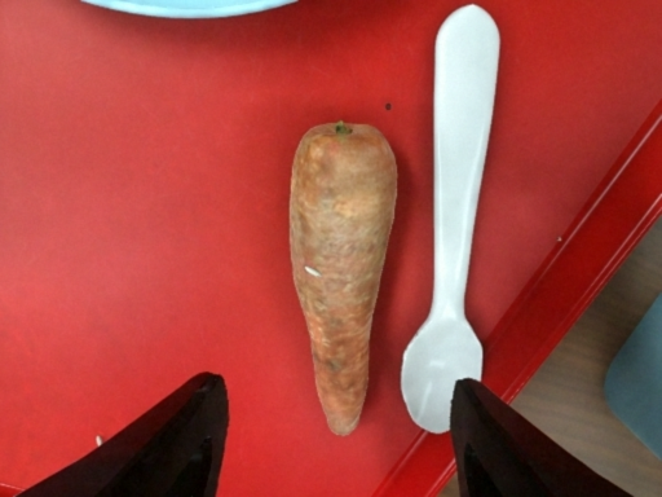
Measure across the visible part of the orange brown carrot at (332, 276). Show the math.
Physical size ≈ 2.9 cm
Endpoints: (293, 274), (379, 280)
Size in pixels = √((379 - 293)² + (280 - 274)²) = 86 px
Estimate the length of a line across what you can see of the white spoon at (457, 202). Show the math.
Physical size ≈ 16.2 cm
Endpoints: (435, 432), (477, 6)
Size in pixels = √((477 - 435)² + (432 - 6)²) = 428 px
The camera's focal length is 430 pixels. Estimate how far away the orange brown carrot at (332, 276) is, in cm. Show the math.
Depth = focal length × physical size / size in pixels = 430 × 2.9 / 86 = 14.5 cm
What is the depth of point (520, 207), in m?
0.162
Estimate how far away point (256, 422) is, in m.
0.193
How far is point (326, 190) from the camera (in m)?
0.121
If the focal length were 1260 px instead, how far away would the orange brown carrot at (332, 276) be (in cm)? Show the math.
Depth = focal length × physical size / size in pixels = 1260 × 2.9 / 86 = 42.5 cm
